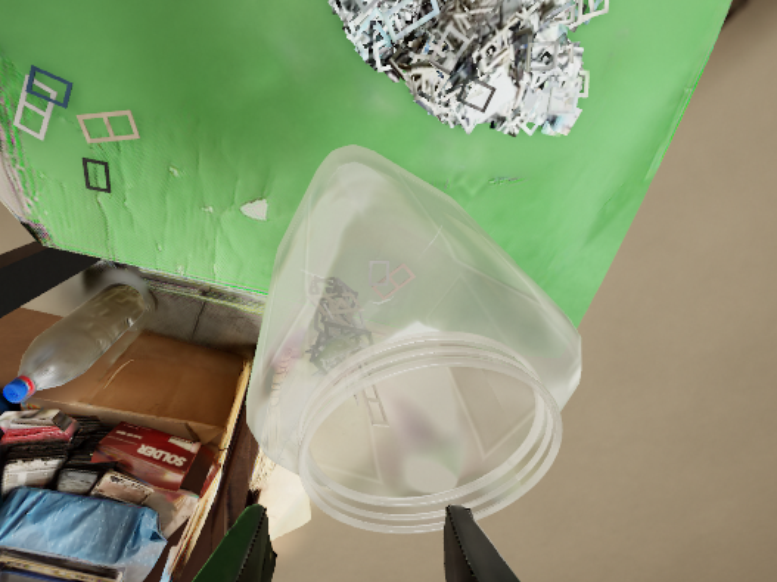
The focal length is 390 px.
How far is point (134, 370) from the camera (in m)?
0.717
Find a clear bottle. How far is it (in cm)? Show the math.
Position in the image: (99, 327)
Edges: (65, 315), (97, 360)
Size in pixels = sqrt((97 - 65)^2 + (360 - 315)^2) = 55 px
Physical size ≈ 9.0 cm
Distance from the camera = focal length * physical size / size in pixels = 390 * 9.0 / 55 = 63.8 cm
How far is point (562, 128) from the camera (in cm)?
25.0
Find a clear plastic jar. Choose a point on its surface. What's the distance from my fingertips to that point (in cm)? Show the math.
Where the fingertips would meet: at (356, 524), depth ≈ 9.0 cm
Clear plastic jar: at (367, 288), depth ≈ 10.9 cm
Ahead = object depth - fingertip depth = 10.9 - 9.0 = 1.9 cm
Right of the fingertips ≈ 0.3 cm
Down from the fingertips ≈ -5.5 cm
Distance = sqrt(ahead^2 + right^2 + down^2) = sqrt(1.9^2 + 0.3^2 + (-5.5)^2) = 5.8 cm
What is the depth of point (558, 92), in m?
0.237
